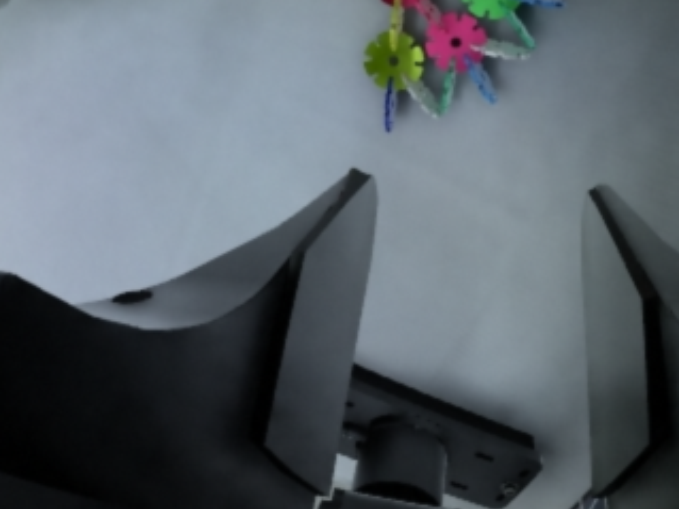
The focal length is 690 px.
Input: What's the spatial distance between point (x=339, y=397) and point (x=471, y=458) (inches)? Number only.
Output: 15.2
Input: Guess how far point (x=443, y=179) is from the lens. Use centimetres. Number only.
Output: 40.1
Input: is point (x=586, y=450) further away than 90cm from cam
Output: No.
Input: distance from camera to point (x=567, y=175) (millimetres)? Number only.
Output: 383
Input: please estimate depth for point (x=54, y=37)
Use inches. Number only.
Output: 15.9
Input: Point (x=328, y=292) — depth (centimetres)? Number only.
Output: 11.5
